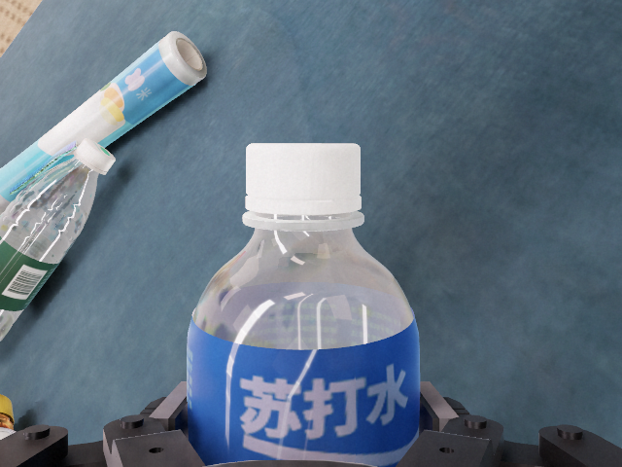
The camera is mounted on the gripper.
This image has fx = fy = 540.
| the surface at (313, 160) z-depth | 127 millimeters |
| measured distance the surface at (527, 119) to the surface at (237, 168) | 213 millimeters |
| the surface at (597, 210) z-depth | 249 millimeters |
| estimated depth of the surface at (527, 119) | 288 millimeters |
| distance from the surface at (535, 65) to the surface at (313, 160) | 224 millimeters |
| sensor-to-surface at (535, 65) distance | 298 millimeters |
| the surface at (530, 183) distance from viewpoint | 273 millimeters |
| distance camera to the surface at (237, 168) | 415 millimeters |
